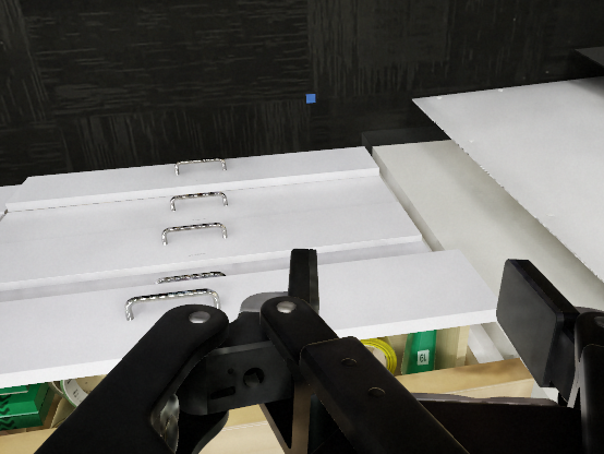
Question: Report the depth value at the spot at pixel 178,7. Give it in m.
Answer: Close to 1.156m.

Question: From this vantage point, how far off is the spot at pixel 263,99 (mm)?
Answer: Estimated at 1278mm.

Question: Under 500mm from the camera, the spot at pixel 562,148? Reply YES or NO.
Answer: NO

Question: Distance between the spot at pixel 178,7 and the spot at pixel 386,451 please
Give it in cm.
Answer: About 123.6cm apart.

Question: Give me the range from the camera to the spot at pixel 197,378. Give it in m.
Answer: Its depth is about 0.109m.

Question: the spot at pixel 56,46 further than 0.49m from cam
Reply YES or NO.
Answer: YES

